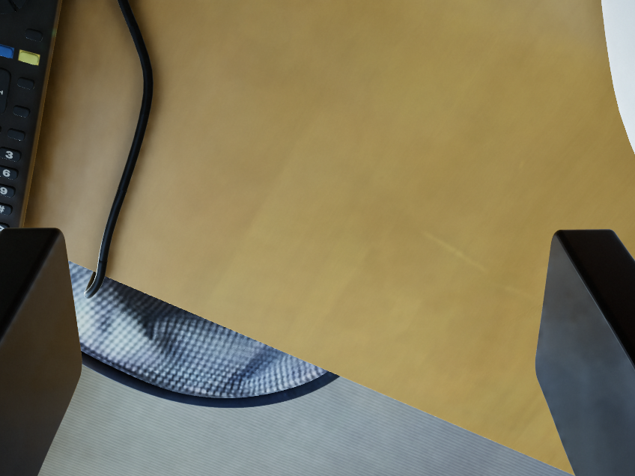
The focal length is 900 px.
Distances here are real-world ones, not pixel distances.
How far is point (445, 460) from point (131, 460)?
0.54m

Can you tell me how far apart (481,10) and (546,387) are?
0.32m

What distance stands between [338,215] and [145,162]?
0.10 meters

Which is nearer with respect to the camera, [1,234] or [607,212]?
[1,234]

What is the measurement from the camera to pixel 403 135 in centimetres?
43.6

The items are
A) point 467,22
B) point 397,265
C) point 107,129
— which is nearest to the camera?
point 467,22

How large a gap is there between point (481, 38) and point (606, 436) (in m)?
0.34

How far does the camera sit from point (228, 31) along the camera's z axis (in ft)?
1.35

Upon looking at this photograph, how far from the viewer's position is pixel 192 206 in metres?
0.46

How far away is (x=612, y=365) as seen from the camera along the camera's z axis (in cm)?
8.9

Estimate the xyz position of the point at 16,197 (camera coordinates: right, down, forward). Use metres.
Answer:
(-0.143, -0.019, 0.428)

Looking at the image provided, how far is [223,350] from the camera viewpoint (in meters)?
0.92

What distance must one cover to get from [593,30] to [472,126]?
0.226ft

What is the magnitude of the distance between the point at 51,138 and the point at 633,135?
0.882 ft

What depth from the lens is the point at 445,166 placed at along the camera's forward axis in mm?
444

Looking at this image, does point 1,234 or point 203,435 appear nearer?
point 1,234

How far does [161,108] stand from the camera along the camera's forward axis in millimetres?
429

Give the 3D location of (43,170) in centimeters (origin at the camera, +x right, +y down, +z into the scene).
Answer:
(-13.6, -3.4, 44.6)

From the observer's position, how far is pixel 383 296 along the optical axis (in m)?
0.48

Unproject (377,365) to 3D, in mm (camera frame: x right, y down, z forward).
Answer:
(34, 71, 506)

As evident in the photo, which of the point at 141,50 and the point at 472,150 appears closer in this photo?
the point at 141,50

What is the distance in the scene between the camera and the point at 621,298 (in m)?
0.09

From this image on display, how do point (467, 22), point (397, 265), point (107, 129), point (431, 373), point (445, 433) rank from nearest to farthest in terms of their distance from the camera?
point (467, 22) → point (107, 129) → point (397, 265) → point (431, 373) → point (445, 433)
